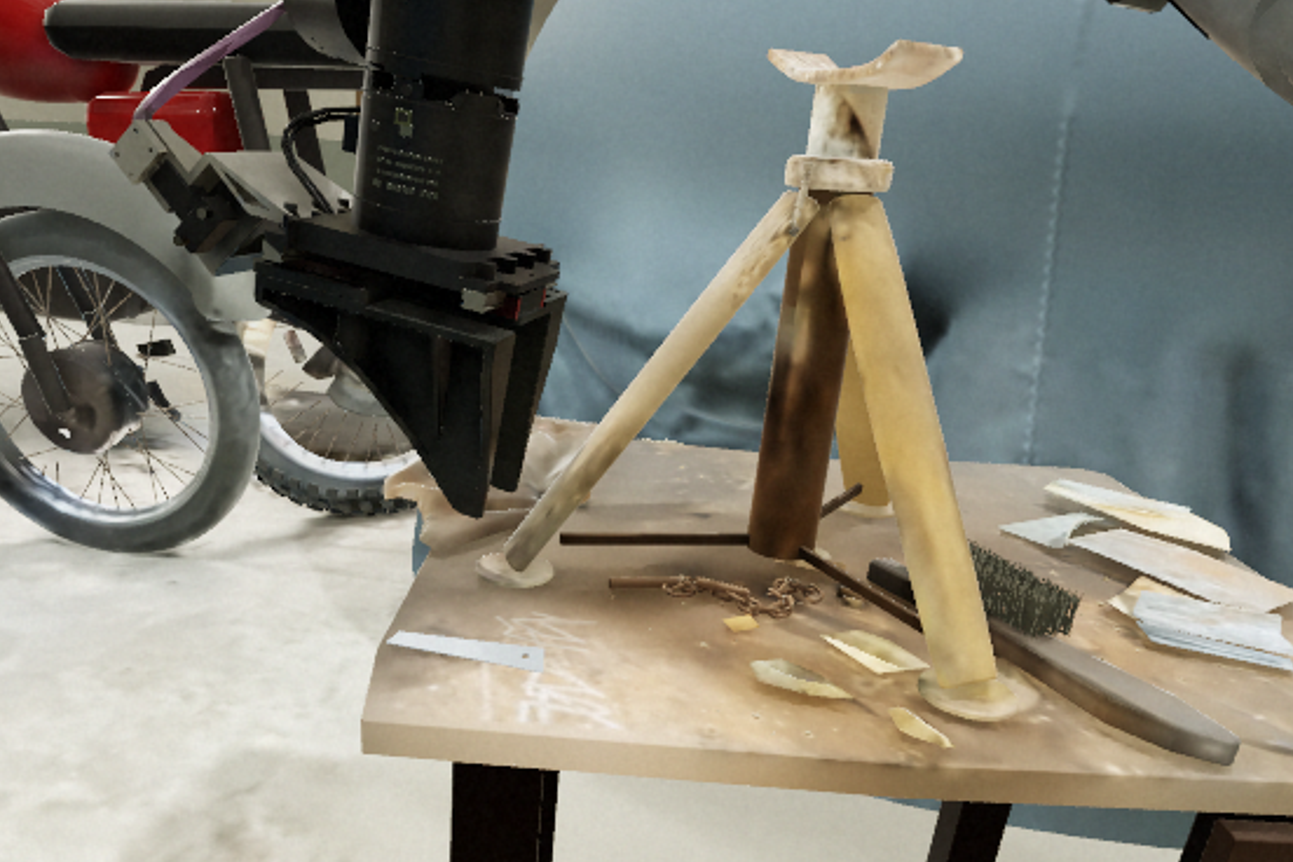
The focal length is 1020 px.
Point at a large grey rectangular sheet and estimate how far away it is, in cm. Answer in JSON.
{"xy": [1127, 551], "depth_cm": 60.2}
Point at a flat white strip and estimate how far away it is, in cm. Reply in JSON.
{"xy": [448, 645], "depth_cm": 45.6}
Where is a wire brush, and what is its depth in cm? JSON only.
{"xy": [1027, 638], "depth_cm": 47.4}
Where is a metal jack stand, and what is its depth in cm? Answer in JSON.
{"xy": [821, 329], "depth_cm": 49.2}
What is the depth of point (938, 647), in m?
0.436
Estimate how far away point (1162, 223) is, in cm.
79.7
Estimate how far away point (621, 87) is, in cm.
103.6
